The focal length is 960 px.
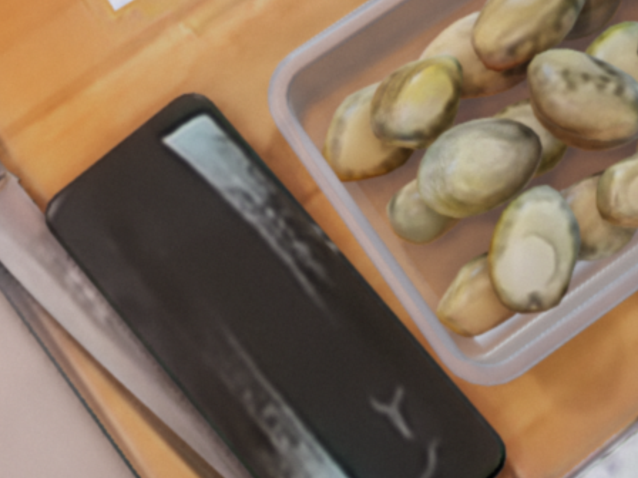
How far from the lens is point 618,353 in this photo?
0.45m

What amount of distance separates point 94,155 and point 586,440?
269 mm

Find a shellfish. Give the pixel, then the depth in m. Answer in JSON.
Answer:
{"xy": [597, 101], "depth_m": 0.413}

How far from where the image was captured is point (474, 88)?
45.0cm

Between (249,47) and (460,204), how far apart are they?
13.7cm

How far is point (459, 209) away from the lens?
0.41 m

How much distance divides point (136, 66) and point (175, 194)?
0.07 meters

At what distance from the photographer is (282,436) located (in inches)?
16.79

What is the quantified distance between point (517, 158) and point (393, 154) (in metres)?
0.06

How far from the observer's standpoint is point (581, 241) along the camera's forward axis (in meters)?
0.43

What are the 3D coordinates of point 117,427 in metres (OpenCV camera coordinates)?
(-0.091, 0.086, 0.457)

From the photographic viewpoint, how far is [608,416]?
442 millimetres

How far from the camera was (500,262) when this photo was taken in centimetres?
41.2

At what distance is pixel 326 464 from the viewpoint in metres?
0.42

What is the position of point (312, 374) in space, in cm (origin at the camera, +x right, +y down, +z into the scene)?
(-0.2, 6.0, 42.9)
